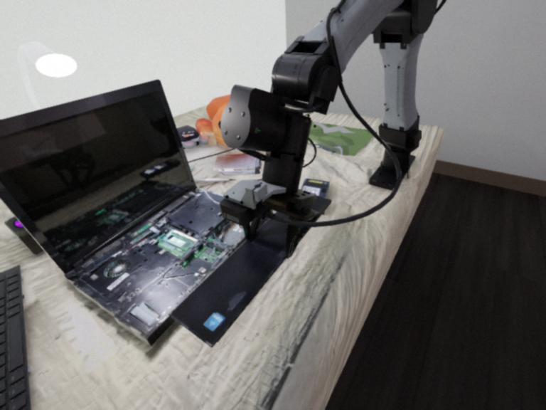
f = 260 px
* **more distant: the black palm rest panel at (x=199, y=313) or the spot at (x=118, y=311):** The spot at (x=118, y=311)
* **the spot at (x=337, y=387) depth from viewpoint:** 72.4 centimetres
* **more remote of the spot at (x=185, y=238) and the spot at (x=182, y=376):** The spot at (x=185, y=238)
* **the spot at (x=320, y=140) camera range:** 90.6 centimetres
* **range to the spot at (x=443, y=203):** 135.1 centimetres
